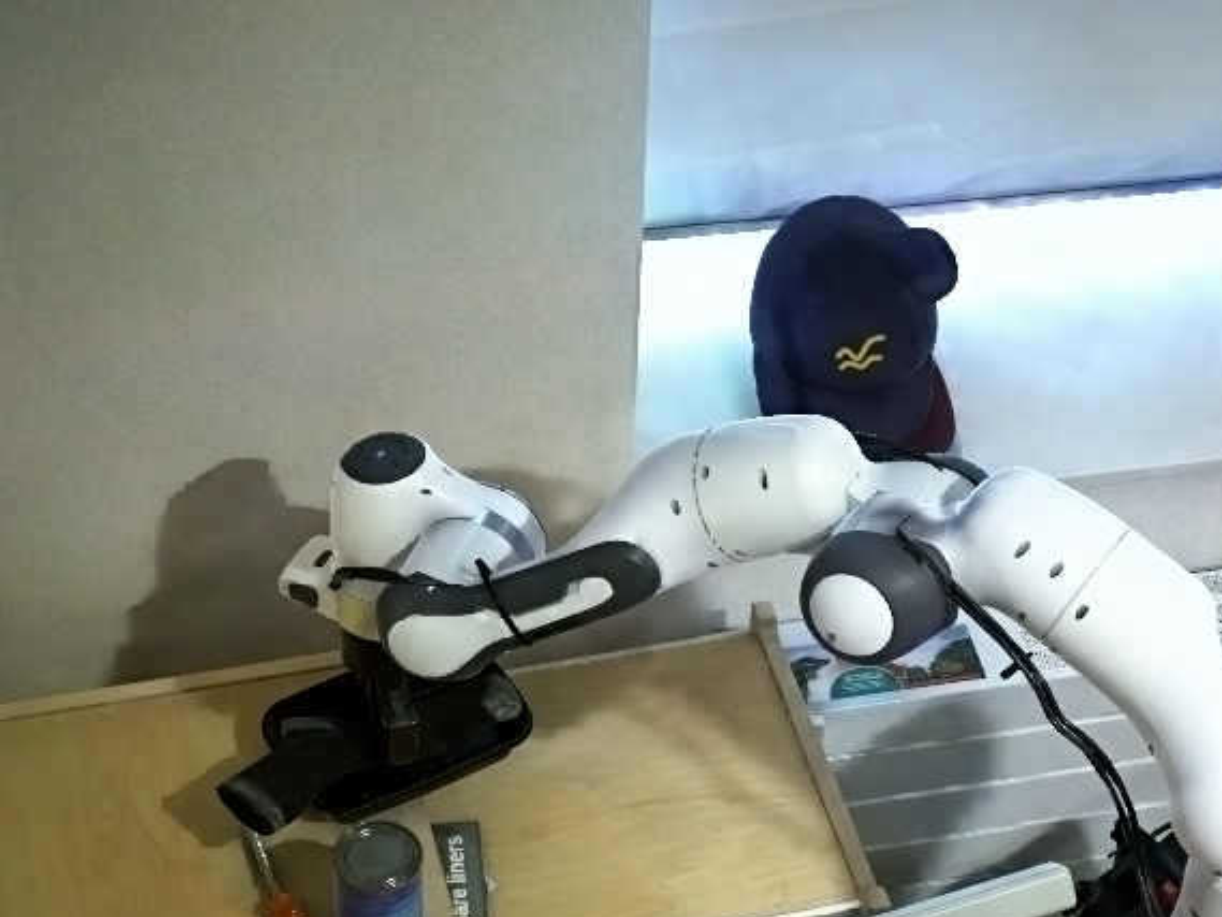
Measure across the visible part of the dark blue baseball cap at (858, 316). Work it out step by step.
True size ≈ 18.5 cm
Edge pixels: (752, 292), (936, 334)
Size in the image = √((936 - 752)² + (334 - 292)²) = 189 px
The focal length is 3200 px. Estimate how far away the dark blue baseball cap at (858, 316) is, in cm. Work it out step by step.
Distance = focal length · true size / size in the image = 3200 · 18.5 / 189 = 313.2 cm
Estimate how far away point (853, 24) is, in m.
3.146
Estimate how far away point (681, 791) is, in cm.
291.7
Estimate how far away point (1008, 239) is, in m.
3.380
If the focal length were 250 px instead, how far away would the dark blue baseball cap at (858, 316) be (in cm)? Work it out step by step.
Distance = focal length · true size / size in the image = 250 · 18.5 / 189 = 24.5 cm
